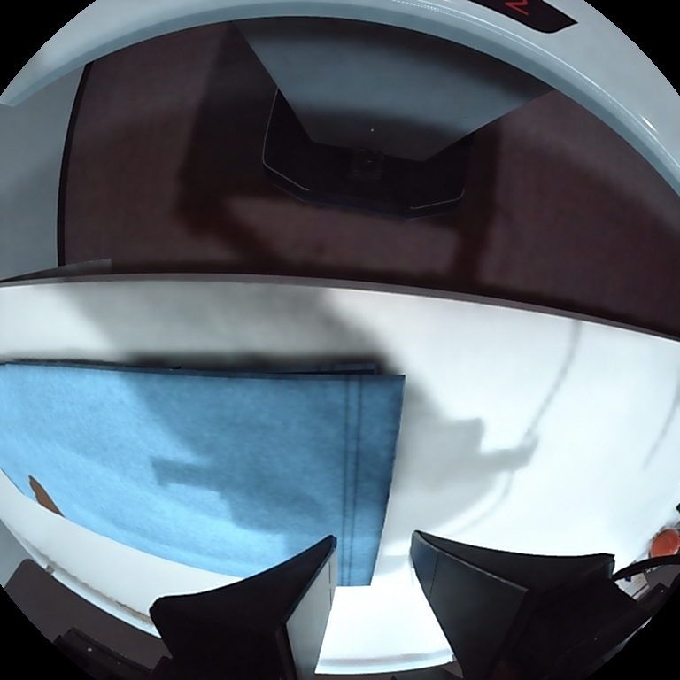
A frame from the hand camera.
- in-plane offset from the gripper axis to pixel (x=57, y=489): 23.1 centimetres left, then 2.7 centimetres down
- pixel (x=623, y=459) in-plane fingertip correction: 18.8 centimetres right, then 0.2 centimetres up
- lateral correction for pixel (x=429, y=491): right
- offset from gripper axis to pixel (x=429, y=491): 2.8 centimetres right, then 1.6 centimetres up
